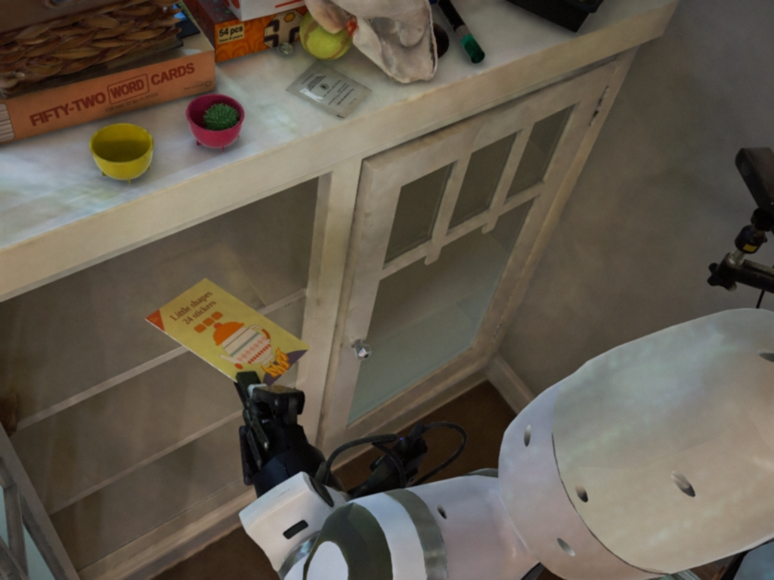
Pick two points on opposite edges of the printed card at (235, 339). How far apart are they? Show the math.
Physical size: about 14.6 cm
Edge pixels: (174, 299), (285, 372)
Size in pixels = sqrt((285 - 174)^2 + (372 - 299)^2) = 133 px
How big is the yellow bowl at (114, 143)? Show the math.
Physical size: about 5.9 cm
Edge pixels: (89, 147), (151, 157)
Size in pixels = sqrt((151 - 89)^2 + (157 - 147)^2) = 63 px
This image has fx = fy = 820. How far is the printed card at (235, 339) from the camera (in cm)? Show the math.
Depth = focal length * physical size / size in pixels = 820 * 14.6 / 133 = 90.0 cm
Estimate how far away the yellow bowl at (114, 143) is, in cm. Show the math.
Depth = focal length * physical size / size in pixels = 820 * 5.9 / 63 = 76.8 cm
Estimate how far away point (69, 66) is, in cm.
78.8
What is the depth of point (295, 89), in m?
0.937
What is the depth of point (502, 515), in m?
0.615
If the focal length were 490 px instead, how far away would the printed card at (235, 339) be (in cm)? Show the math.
Depth = focal length * physical size / size in pixels = 490 * 14.6 / 133 = 53.8 cm
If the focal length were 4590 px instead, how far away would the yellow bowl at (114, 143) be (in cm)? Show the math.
Depth = focal length * physical size / size in pixels = 4590 * 5.9 / 63 = 429.9 cm
